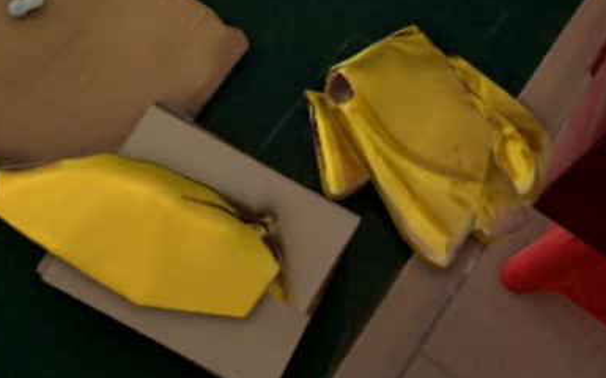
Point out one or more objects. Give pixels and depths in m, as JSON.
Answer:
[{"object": "stool", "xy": [572, 270], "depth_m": 1.456}]

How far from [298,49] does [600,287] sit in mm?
786

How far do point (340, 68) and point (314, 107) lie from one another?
0.043m

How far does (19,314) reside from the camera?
29.50 inches

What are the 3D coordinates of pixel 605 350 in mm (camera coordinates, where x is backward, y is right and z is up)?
(-1592, 513, -274)

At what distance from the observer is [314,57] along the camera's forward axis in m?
0.870

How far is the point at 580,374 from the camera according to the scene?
1.570 m

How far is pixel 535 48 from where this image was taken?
35.96 inches

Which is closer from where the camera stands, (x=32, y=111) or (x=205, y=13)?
(x=32, y=111)

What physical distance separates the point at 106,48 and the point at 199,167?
0.162m

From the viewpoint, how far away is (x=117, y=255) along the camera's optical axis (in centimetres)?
71.0

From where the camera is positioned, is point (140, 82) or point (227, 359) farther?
point (140, 82)

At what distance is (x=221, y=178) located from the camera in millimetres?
755

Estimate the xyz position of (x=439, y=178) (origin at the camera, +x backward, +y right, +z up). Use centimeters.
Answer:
(-81.8, 11.9, 0.9)

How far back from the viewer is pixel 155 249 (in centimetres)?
71.4

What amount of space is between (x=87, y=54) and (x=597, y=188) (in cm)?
57.5

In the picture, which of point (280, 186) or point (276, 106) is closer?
point (280, 186)

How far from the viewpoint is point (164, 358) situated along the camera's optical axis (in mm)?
756
